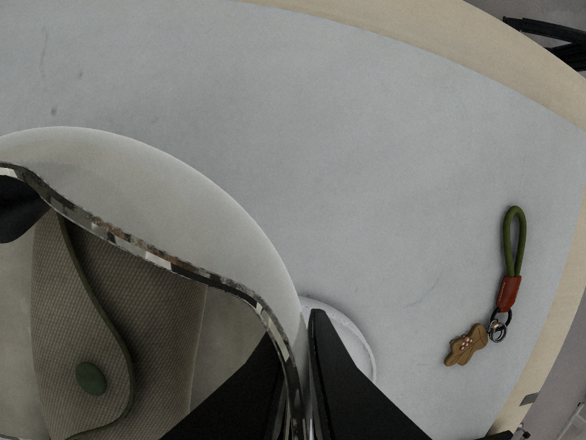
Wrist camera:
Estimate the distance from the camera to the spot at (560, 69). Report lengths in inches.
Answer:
9.9
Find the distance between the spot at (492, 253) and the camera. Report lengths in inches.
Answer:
10.1
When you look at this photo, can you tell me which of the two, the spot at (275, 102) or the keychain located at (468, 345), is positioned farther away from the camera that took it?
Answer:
keychain located at (468, 345)
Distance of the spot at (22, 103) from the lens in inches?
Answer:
6.9
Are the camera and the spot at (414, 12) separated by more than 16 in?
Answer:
No.
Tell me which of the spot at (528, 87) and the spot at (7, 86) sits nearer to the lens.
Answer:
spot at (7, 86)
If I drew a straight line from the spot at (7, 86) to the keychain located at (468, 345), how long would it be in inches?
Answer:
18.1
